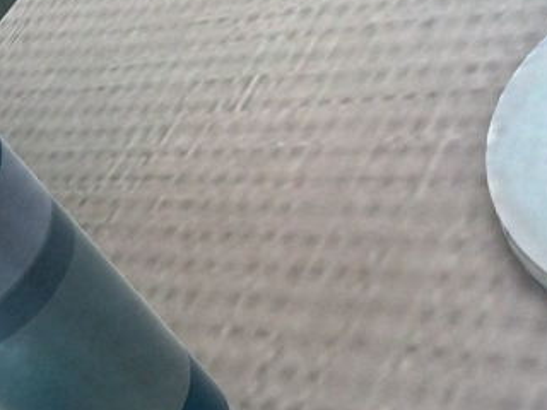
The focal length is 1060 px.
| pixel (x=440, y=344) observed depth | 0.269 meters |
| pixel (x=16, y=347)/pixel (x=77, y=173) farther from lens | pixel (x=77, y=173) |
| depth to pixel (x=4, y=24) | 0.496 meters |
| depth to pixel (x=274, y=76) | 0.375 meters |
| pixel (x=11, y=35) camera range | 0.486 meters |
| pixel (x=370, y=159) distance from viewpoint | 0.325 meters |
